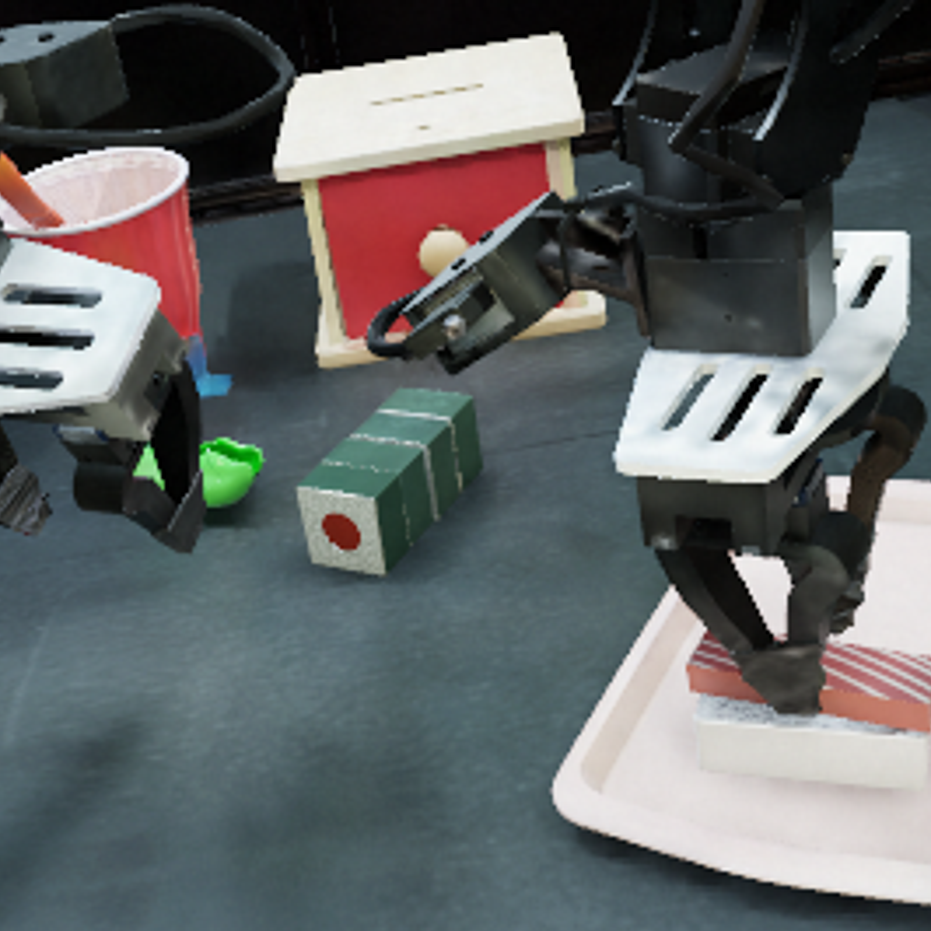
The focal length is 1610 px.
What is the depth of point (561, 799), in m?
0.515
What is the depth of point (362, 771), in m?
0.564
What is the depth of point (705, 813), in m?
0.514
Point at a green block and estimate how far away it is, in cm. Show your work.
Position in the image: (397, 432)
Edge pixels: (383, 413), (458, 487)
Size in pixels = sqrt((458 - 383)^2 + (487 - 413)^2) = 105 px
Physical size ≈ 4.5 cm
Depth = focal length * physical size / size in pixels = 1610 * 4.5 / 105 = 69.0 cm
